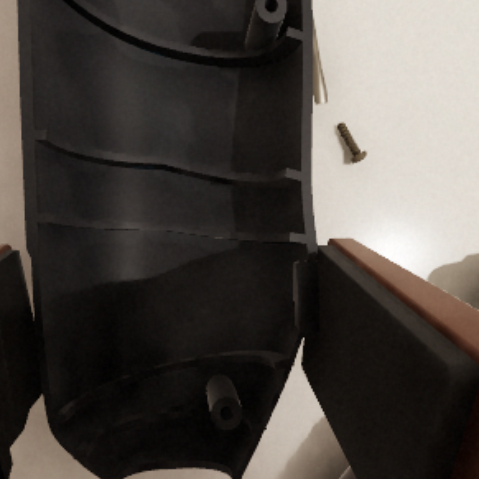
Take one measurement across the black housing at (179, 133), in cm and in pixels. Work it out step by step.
Physical span ≈ 4.6 cm
Endpoints: (21, 142), (312, 127)
Span in the image = √((312 − 21)² + (142 − 127)²) = 291 px
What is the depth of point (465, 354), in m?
0.034
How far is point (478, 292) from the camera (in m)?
0.120
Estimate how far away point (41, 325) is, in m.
0.060
